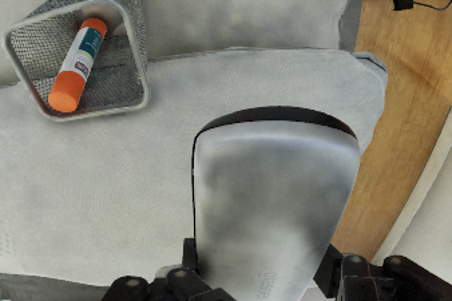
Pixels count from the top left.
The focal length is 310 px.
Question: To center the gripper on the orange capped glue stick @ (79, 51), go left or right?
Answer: left

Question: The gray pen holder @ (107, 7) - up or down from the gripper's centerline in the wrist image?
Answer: up

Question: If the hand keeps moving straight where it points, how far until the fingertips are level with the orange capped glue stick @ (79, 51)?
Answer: around 4.3 inches

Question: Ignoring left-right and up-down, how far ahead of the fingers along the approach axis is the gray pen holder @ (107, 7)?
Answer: around 5.5 inches

